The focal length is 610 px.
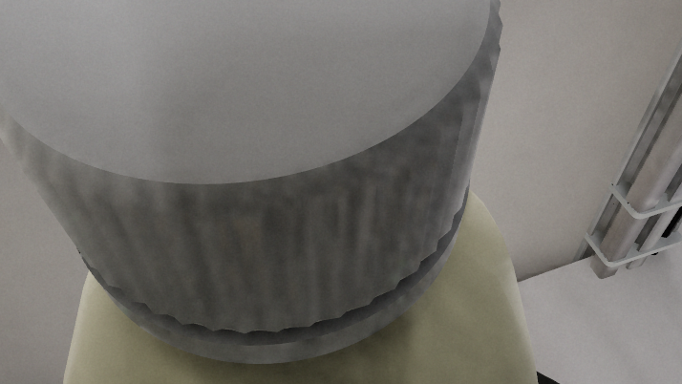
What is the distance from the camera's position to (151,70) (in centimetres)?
3.1

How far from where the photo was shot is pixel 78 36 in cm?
3.2

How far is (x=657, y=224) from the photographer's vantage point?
1.060 feet

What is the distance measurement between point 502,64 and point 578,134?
0.235ft

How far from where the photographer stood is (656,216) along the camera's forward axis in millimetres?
327

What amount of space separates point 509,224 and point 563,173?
3.9 cm

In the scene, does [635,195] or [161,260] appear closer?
[161,260]

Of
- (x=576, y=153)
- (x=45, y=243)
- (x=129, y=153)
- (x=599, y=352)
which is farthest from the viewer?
(x=599, y=352)

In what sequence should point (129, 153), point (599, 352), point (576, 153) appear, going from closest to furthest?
point (129, 153), point (576, 153), point (599, 352)

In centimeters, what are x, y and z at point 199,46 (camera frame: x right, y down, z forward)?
(-0.7, -0.8, 3.1)

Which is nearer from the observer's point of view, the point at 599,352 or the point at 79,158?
the point at 79,158

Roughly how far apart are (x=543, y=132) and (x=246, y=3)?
0.826 ft

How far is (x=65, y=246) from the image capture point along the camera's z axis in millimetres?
212

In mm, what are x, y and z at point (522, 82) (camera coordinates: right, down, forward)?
(71, -43, 238)

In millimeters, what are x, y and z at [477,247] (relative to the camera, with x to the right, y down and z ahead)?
(15, 6, 67)

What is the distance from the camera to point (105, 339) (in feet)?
0.199

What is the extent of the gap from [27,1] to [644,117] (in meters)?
0.296

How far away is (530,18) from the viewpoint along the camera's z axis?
0.704 feet

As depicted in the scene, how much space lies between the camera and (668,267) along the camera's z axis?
1.172 ft

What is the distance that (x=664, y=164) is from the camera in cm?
27.9

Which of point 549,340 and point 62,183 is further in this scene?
point 549,340

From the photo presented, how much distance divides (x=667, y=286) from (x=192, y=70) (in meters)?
0.378

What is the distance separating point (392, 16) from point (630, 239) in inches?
13.04
